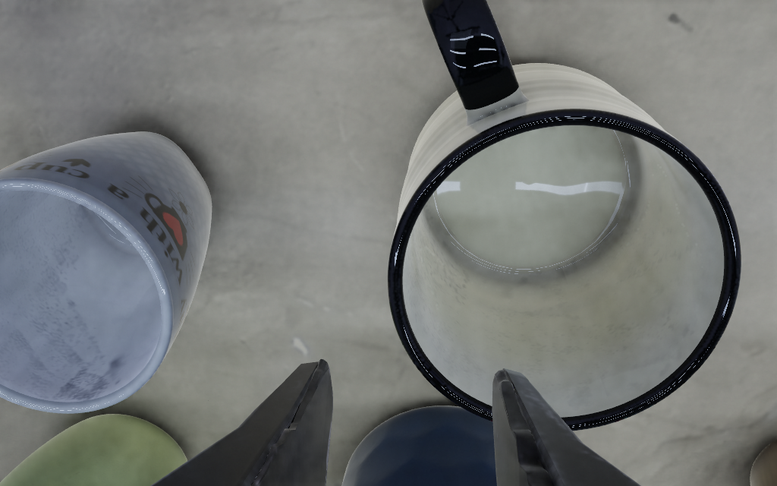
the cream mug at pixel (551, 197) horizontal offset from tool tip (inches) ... right by 2
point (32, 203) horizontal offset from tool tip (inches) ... left by 5
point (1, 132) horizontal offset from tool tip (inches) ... left by 6
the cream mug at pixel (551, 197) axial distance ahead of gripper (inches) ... 5
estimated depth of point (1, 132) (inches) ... 12
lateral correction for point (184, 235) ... left
